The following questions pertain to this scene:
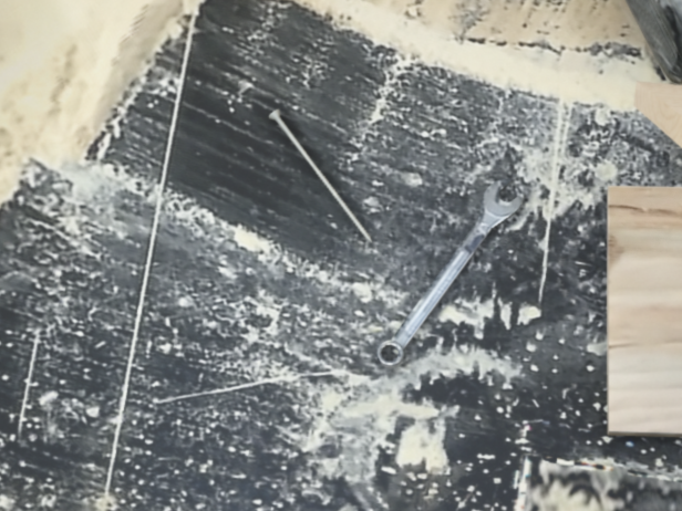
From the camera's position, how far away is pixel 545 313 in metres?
1.479

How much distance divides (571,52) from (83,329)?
0.424 meters

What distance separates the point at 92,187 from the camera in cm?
152.5

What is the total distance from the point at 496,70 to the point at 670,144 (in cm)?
14.3

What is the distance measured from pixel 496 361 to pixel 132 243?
11.31 inches

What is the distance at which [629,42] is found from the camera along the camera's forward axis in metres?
1.526

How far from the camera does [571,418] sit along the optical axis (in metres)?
1.458

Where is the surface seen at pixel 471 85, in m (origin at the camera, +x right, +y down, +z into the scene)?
(0.099, -0.129, 1.526)

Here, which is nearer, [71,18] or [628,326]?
[628,326]

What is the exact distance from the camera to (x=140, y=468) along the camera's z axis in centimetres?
147.0

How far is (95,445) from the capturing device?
1.476m

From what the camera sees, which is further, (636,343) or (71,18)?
(71,18)

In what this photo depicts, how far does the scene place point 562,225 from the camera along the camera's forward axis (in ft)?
4.903

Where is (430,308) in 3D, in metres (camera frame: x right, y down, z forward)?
(0.066, 0.039, 1.480)

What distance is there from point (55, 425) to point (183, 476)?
0.103 metres

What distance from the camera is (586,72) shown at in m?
1.523
